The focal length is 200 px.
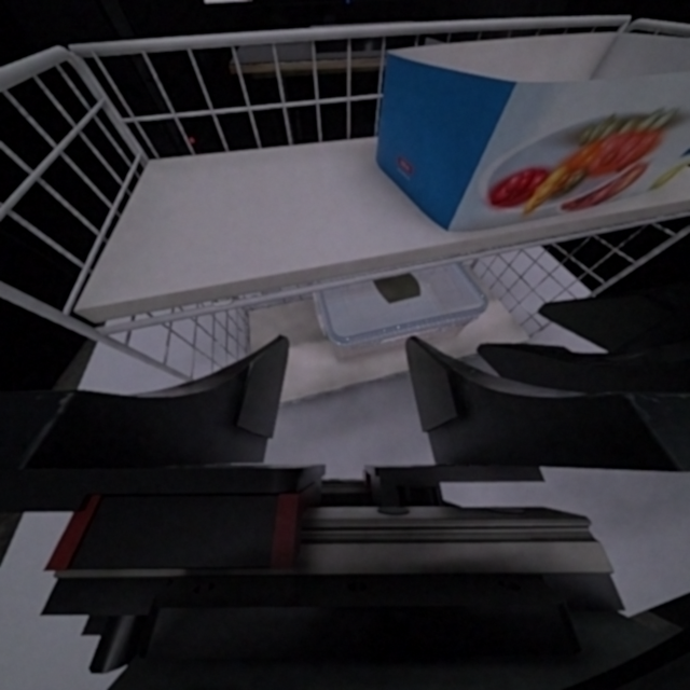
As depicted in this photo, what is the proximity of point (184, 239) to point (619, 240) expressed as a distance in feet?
4.920

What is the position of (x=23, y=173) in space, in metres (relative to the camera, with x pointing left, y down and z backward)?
(1.081, -0.577, -0.682)

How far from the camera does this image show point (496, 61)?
0.138 m

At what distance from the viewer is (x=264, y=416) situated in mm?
110

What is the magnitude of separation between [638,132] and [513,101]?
0.236ft

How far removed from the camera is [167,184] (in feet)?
0.446

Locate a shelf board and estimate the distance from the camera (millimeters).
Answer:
(327,187), 135 millimeters

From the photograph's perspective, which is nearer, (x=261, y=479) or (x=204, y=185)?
(x=261, y=479)

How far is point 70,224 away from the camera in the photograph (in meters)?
0.826

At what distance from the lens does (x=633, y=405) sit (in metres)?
0.034

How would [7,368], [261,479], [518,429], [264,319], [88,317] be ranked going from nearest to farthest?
[261,479] → [518,429] → [88,317] → [264,319] → [7,368]

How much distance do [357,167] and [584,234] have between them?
0.514 ft

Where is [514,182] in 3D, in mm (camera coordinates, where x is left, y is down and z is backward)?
(-77, -73, -92)

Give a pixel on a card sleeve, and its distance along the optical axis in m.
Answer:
(548, 120), 0.074 m

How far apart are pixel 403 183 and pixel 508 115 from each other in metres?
0.062

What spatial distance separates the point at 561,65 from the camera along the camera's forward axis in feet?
0.487

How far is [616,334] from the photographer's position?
0.170 meters

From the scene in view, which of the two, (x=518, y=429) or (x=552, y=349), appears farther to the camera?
(x=552, y=349)

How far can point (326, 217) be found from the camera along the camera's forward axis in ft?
0.383

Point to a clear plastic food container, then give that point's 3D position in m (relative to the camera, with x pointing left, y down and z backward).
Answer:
(342,352), at (0.003, 0.008, -0.240)
